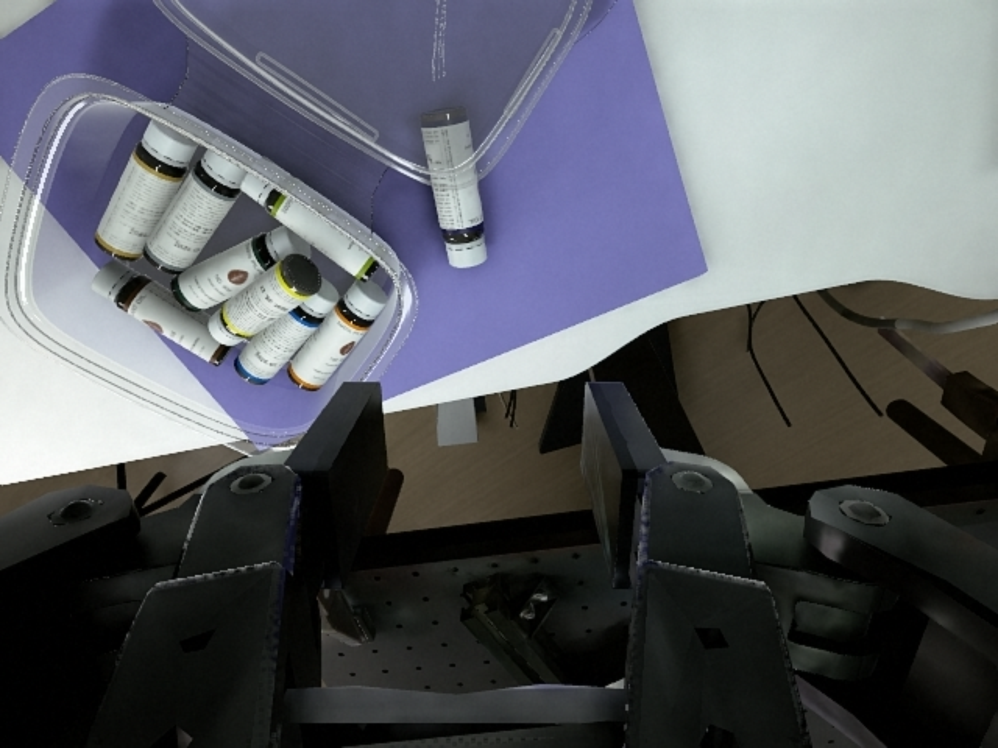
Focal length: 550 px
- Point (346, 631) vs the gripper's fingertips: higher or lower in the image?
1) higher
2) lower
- 2
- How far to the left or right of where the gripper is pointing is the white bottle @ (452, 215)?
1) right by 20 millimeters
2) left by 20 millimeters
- 2
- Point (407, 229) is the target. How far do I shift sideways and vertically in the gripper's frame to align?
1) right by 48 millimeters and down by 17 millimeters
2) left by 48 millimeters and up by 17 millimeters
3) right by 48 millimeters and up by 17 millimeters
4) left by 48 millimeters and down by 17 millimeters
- 2
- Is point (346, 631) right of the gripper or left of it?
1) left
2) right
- 1
